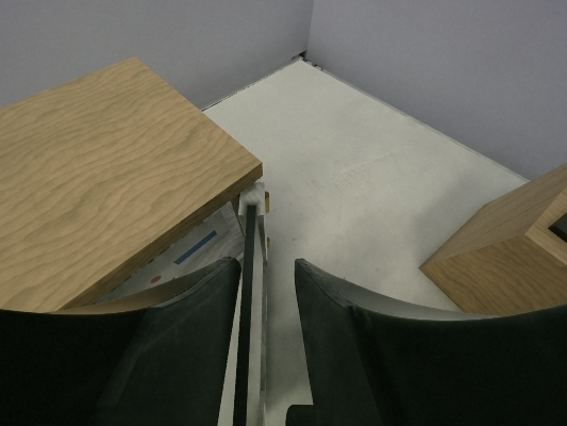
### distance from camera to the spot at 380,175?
Approx. 0.313 m

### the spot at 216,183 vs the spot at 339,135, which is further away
The spot at 339,135

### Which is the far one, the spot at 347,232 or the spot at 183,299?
The spot at 347,232

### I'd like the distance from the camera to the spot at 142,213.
Approx. 0.088 m

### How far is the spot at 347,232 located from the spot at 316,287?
Approx. 0.213 m

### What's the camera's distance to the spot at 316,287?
Approx. 0.064 m

